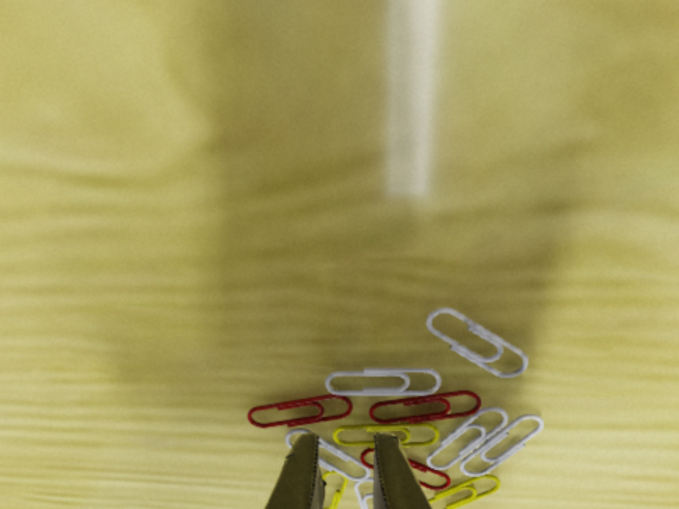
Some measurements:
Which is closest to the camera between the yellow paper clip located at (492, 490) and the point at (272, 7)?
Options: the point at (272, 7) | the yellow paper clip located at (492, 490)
the point at (272, 7)
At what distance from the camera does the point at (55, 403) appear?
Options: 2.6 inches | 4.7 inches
4.7 inches
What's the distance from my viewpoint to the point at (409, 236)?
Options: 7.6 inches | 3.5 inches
3.5 inches
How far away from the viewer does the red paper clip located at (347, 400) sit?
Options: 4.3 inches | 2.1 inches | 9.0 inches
4.3 inches
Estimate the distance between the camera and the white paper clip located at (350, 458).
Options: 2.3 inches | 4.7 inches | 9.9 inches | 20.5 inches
4.7 inches
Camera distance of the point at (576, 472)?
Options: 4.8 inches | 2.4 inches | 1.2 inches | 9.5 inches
4.8 inches
